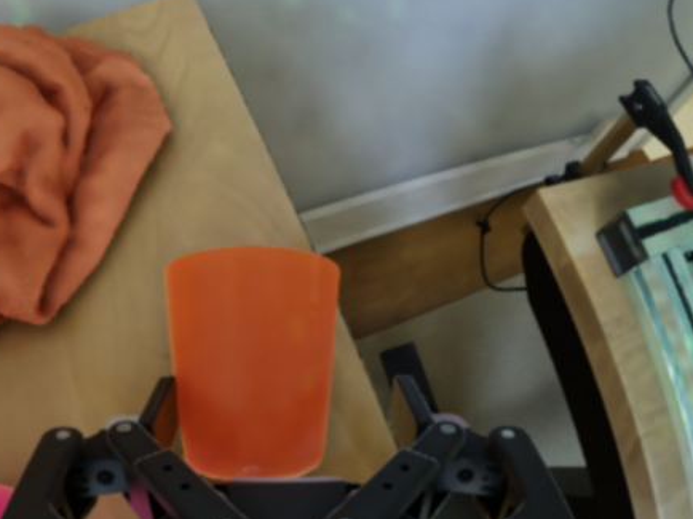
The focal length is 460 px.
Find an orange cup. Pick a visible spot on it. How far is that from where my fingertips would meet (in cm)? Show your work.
Where the fingertips would meet: pixel (285, 382), depth ~ 19.3 cm
Orange cup: pixel (224, 318), depth ~ 16.3 cm
Ahead = object depth - fingertip depth = 16.3 - 19.3 = -3.0 cm
Right of the fingertips ~ -2.2 cm
Down from the fingertips ~ -2.8 cm
Total distance = sqrt(ahead**2 + right**2 + down**2) = sqrt((-3.0)**2 + (-2.2)**2 + (-2.8)**2) = 4.7 cm
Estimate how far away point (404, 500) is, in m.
0.100
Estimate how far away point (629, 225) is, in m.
0.249
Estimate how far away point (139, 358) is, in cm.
22.8
